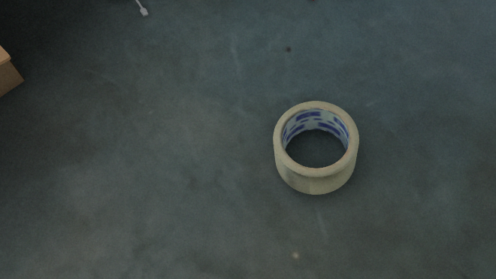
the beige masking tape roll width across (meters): 0.10
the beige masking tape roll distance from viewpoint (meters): 0.62
